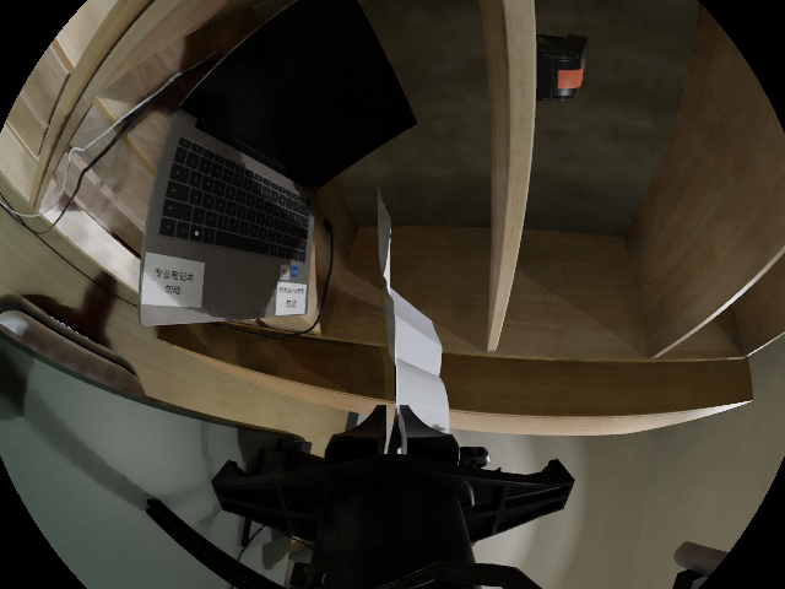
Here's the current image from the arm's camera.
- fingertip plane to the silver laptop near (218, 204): 13.0 cm
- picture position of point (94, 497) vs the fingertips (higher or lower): lower
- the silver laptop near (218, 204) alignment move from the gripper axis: 21.0 cm to the left, 18.1 cm up
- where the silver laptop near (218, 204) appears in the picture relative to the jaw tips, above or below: above
